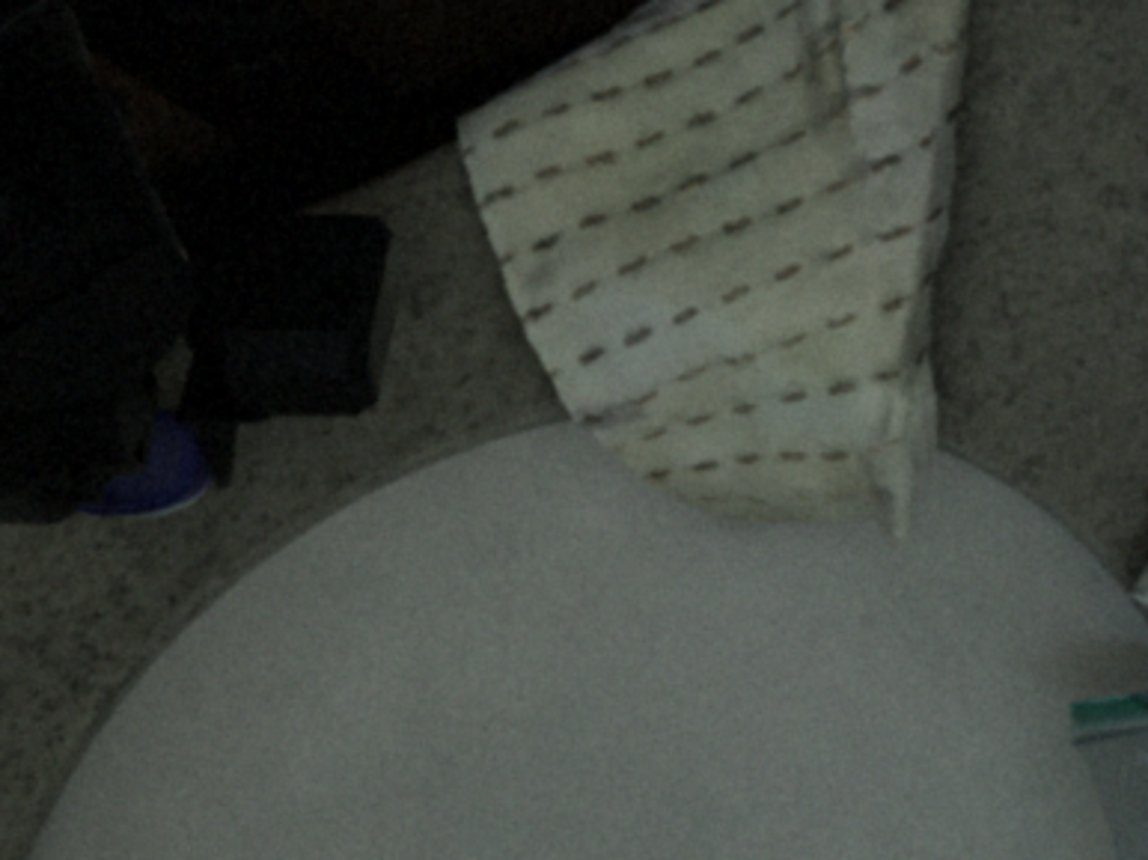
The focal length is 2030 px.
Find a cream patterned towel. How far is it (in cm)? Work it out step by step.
Position in the image: (658, 153)
Edges: (467, 168), (948, 212)
Apparent span = sqrt((948 - 467)^2 + (212 - 168)^2) = 483 px
Real span ≈ 16.7 cm
Depth = focal length * real span / apparent span = 2030 * 16.7 / 483 = 70.2 cm
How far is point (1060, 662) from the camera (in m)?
0.760
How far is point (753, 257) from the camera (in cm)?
67.5
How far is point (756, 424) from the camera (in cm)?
69.5
